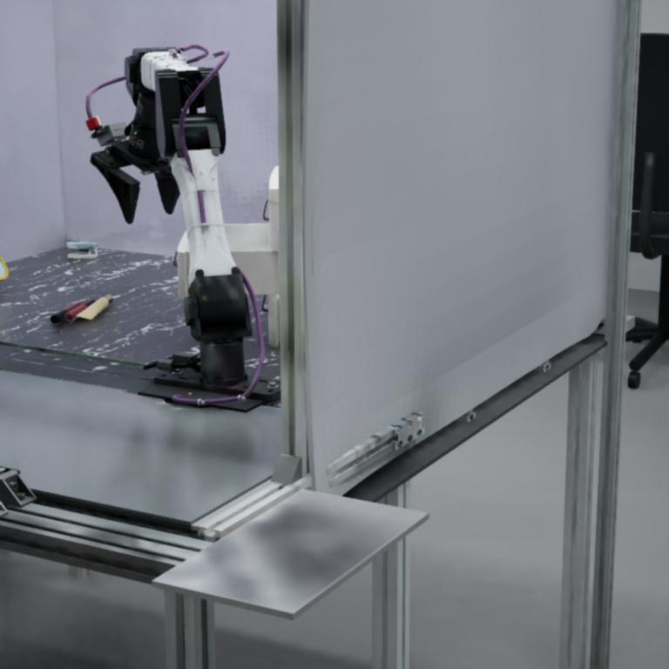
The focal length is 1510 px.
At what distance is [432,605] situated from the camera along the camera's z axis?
324.8 cm

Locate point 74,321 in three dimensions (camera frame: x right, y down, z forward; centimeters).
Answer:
(-43.9, -2.1, 255.4)

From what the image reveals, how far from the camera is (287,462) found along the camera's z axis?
1.803 m

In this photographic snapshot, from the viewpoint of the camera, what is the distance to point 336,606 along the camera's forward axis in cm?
324.6

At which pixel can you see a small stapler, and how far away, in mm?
(93,249), 3070 mm

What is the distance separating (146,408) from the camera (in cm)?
207.7

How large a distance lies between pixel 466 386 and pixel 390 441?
0.251 meters

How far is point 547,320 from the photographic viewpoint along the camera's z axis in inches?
97.81

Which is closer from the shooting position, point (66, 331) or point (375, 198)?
point (375, 198)

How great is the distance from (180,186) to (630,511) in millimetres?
1970

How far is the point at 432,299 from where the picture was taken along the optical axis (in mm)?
2060

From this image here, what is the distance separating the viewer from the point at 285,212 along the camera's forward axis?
1.741 meters

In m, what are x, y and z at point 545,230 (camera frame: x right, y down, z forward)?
(0.334, -0.165, 2.393)

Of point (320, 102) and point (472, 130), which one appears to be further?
point (472, 130)

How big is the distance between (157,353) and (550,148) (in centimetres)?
69.5

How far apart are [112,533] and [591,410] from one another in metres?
1.270

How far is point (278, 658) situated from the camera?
3008 millimetres

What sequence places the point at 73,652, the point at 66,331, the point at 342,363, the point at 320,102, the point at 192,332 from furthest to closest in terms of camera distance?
1. the point at 73,652
2. the point at 66,331
3. the point at 192,332
4. the point at 342,363
5. the point at 320,102
